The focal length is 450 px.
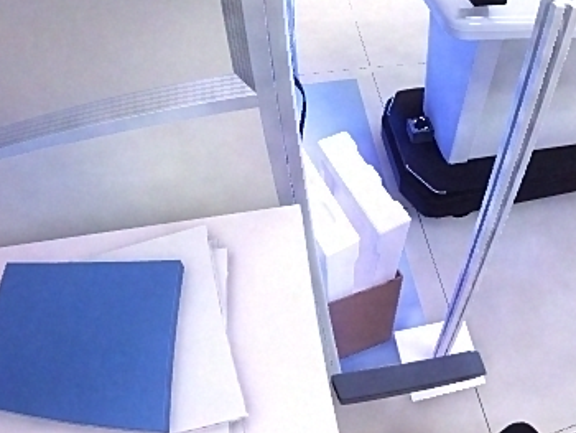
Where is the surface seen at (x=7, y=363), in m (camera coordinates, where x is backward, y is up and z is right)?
(-0.404, -0.151, -0.305)

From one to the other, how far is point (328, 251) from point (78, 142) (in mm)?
461

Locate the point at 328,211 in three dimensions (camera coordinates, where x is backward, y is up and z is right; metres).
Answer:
(-0.821, 0.009, 0.074)

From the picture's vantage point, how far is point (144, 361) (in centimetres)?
39.1

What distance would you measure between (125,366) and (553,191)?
1.35m

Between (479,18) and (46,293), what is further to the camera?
(479,18)

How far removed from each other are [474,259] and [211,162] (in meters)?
0.44

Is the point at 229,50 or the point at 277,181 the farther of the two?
the point at 277,181

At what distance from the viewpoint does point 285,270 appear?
465 millimetres

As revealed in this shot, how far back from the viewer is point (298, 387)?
15.32 inches

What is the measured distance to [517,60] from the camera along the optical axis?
39.68 inches

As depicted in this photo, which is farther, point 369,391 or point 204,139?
point 369,391

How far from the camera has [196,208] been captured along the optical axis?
0.53 meters

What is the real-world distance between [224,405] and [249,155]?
247 millimetres

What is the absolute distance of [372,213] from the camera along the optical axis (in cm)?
79.0

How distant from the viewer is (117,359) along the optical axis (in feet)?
1.29

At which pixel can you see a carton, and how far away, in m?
(359, 328), 1.026 m

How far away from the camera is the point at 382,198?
81.7 centimetres
